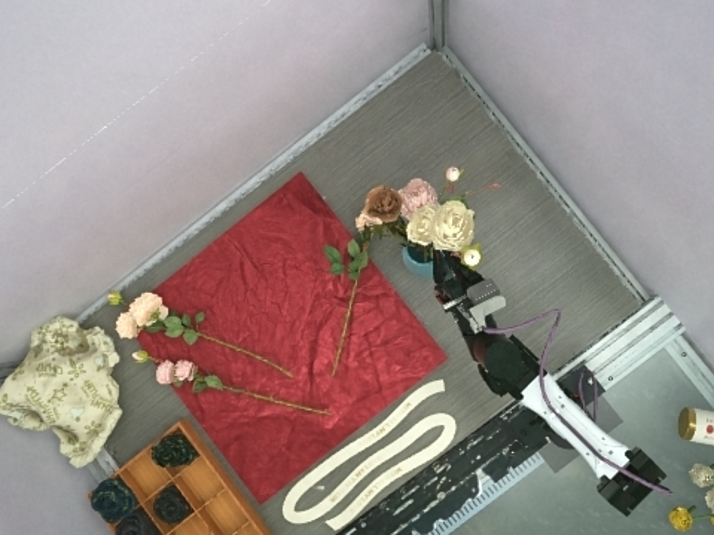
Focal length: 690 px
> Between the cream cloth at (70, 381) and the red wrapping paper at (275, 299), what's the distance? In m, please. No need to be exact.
0.5 m
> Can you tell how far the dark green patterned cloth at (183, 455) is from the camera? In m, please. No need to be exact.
1.5 m
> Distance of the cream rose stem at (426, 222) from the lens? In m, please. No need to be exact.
1.0 m
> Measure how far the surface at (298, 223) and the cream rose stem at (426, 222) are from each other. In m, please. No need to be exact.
0.6 m
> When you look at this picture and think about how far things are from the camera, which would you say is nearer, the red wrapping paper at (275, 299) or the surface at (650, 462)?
The surface at (650, 462)
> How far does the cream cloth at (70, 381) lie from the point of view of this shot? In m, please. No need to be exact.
1.5 m
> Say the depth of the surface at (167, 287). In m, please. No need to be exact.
1.6 m
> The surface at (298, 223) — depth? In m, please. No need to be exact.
1.5 m
